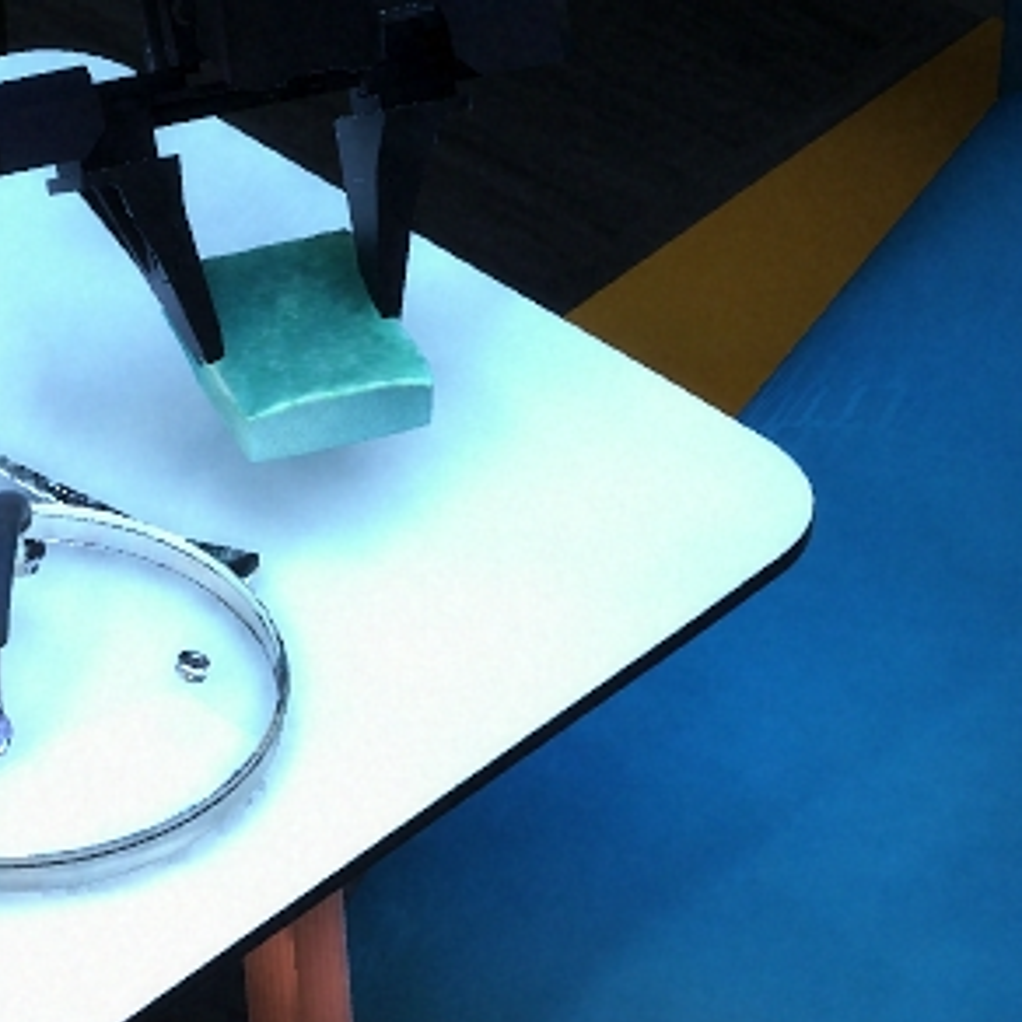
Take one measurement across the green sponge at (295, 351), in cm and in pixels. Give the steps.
Actual span ~ 5.9 cm
Opposite edges: (207, 398), (377, 309)
Span in pixels = sqrt((377 - 207)**2 + (398 - 309)**2) = 192 px
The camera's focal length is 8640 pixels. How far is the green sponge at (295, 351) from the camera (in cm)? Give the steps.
Distance from the camera = focal length * actual span / span in pixels = 8640 * 5.9 / 192 = 265.5 cm
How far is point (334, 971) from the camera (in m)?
2.577
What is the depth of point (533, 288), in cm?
372.8
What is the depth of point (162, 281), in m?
2.587
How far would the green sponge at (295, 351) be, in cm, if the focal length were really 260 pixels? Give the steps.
Distance from the camera = focal length * actual span / span in pixels = 260 * 5.9 / 192 = 8.0 cm
